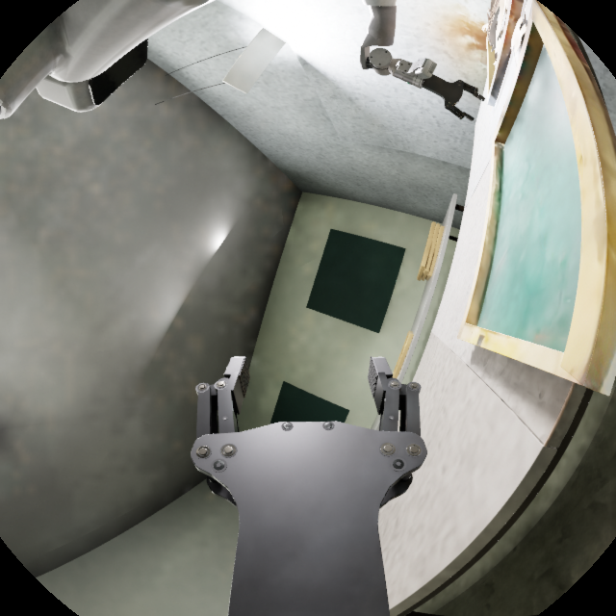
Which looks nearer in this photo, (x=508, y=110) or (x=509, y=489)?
(x=509, y=489)

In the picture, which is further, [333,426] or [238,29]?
[238,29]

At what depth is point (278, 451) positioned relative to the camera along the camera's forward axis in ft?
0.285

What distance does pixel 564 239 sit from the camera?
0.165 metres

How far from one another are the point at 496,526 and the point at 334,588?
9.01 inches

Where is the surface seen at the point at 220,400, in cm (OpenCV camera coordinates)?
(-4.1, 4.3, 11.4)

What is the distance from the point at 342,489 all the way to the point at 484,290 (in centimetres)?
48.1

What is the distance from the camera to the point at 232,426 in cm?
10.0

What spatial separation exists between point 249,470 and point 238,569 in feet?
0.121

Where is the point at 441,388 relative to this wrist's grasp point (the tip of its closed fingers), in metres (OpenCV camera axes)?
(0.329, 0.165, 0.422)

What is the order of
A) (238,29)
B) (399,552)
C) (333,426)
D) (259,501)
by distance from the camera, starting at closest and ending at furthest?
(259,501) → (333,426) → (399,552) → (238,29)

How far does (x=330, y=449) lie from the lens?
88mm

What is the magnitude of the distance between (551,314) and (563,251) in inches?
2.49

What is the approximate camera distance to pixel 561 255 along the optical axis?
0.555 feet

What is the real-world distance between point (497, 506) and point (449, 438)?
0.239m

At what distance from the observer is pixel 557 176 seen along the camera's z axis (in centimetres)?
17.8

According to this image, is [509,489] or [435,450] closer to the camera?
[509,489]

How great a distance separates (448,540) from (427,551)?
0.048 meters

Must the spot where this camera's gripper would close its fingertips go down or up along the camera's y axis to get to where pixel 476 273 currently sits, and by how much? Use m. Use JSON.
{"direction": "up", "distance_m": 0.099}

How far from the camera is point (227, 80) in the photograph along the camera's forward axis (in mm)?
1093

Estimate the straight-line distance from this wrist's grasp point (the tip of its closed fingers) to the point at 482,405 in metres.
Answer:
0.299

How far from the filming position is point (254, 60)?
1054 millimetres

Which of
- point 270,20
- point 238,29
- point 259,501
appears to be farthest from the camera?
point 238,29

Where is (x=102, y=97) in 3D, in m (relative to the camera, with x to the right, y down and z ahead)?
(-0.282, -0.288, 0.200)

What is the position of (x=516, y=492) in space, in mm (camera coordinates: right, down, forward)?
(178, 157, 136)

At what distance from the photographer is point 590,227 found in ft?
0.323

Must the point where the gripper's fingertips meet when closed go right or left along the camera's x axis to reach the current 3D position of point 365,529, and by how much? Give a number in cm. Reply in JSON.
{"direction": "right", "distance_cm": 1.7}
